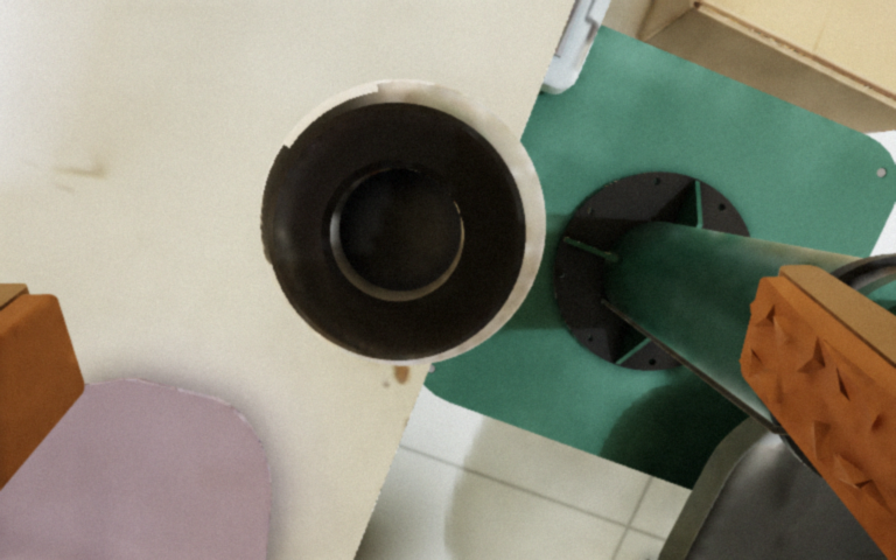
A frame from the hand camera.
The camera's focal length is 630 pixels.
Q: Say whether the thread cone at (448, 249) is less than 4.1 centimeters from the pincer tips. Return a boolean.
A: True
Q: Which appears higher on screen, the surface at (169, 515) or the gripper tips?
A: The gripper tips.
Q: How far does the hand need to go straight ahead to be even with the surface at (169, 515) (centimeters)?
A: About 10.3 centimeters.
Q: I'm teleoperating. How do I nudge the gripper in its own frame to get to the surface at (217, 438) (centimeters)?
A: Left by 7.0 centimeters, down by 10.3 centimeters and forward by 11.0 centimeters.
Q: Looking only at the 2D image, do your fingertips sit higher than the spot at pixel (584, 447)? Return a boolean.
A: True.
